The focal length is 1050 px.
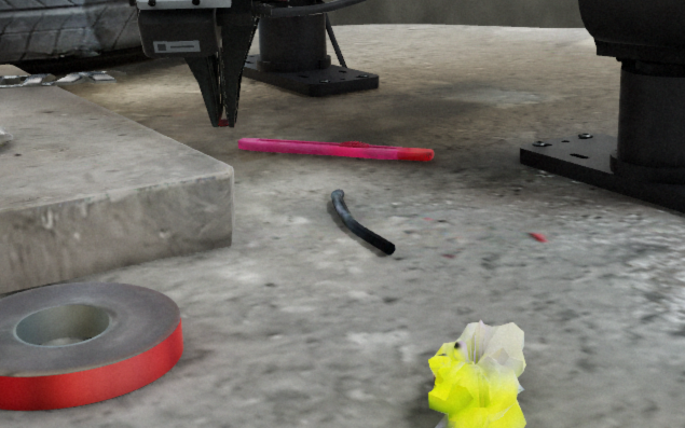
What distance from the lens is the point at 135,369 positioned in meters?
0.377

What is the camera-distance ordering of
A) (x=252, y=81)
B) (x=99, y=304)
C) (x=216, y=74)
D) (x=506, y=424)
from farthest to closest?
(x=252, y=81), (x=216, y=74), (x=99, y=304), (x=506, y=424)

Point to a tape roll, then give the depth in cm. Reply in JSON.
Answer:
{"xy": [117, 353], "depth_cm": 37.8}

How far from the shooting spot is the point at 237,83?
671mm

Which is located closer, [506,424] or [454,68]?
[506,424]

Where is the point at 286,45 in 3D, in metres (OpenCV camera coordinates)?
(-0.050, -0.151, 0.944)

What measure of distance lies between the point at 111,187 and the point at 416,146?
27.5 cm

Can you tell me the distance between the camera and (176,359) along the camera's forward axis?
399 mm

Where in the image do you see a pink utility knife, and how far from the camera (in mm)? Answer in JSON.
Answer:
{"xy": [310, 148], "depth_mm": 699}

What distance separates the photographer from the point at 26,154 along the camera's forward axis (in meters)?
0.566

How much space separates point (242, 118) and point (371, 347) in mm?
442

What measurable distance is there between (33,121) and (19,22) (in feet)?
1.019

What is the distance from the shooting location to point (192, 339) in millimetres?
422

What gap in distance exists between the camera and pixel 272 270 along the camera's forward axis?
1.623 feet

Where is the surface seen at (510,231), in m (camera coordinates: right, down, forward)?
(0.087, 0.009, 0.537)

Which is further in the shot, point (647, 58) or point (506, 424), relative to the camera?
point (647, 58)

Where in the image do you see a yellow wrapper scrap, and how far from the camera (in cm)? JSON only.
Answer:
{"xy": [480, 414], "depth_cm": 32.2}

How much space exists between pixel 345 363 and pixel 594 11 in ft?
0.880

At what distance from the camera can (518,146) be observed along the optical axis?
0.708 m

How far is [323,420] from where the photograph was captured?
354 mm

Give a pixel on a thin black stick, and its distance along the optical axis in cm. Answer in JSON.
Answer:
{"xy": [336, 195], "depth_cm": 58.0}
